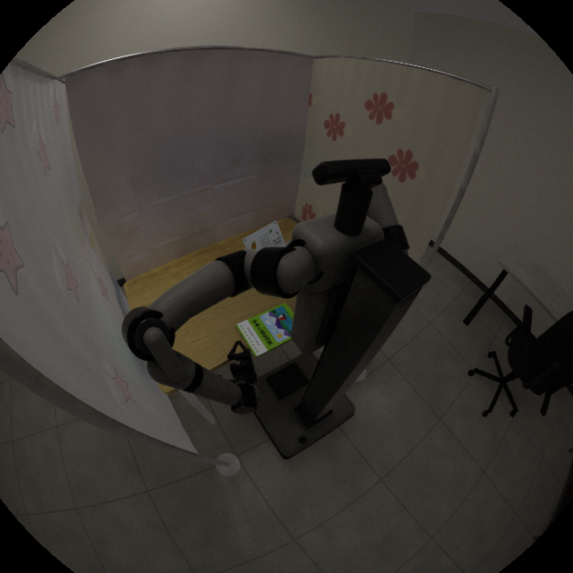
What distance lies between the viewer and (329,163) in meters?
0.35

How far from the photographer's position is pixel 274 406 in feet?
3.87

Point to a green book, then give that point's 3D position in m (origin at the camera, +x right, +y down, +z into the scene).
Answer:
(254,329), at (-0.113, 0.154, 0.856)

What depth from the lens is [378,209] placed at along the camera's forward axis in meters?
0.54

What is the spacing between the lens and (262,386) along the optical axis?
125.2 centimetres

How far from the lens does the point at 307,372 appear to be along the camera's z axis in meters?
1.32

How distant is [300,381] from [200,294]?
1023mm

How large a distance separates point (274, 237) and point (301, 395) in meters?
0.83

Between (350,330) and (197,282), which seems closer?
(197,282)

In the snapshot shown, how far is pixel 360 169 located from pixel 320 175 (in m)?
0.08

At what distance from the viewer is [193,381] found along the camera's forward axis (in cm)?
41.3

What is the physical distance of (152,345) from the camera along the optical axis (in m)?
0.34

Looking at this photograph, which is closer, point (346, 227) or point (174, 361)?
point (174, 361)

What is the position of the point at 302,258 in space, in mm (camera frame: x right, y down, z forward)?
(28, -51, 438)

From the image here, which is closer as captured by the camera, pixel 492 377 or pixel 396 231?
pixel 396 231

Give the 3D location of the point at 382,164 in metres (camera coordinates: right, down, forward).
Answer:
(0.185, -0.234, 0.406)

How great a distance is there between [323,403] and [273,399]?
1.555 ft

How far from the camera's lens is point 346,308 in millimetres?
505
